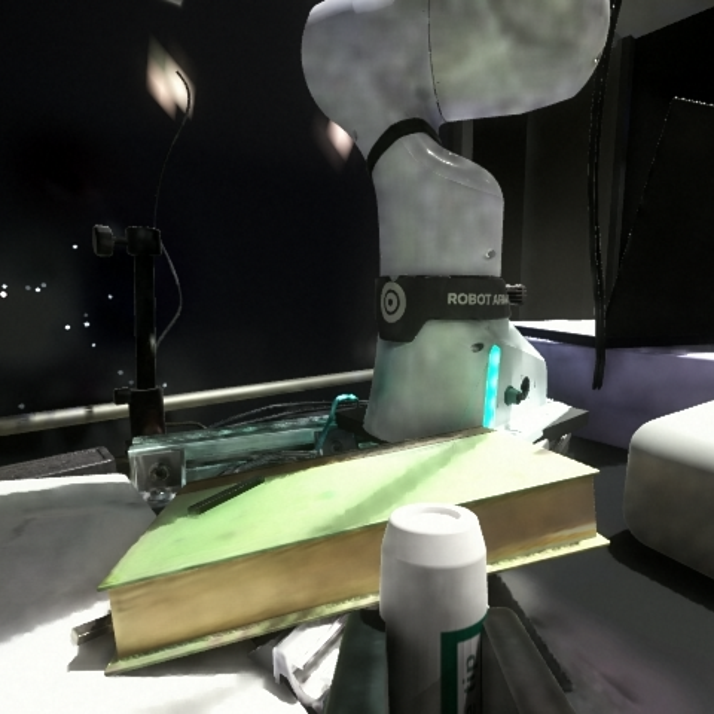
Could you work out the full three-part move from my fingertips to the dark thin bar at (258, 481)?
[1] 9 cm left, 0 cm up, 19 cm forward
[2] 9 cm right, 0 cm up, 19 cm forward
-> 1
How far back from the lens is the green book at (301, 571)?
[1] 32 cm
[2] 18 cm
-> 2
side-to-side offset of the green book at (301, 571) from fingertips
[1] 5 cm right
[2] 5 cm left
-> 2
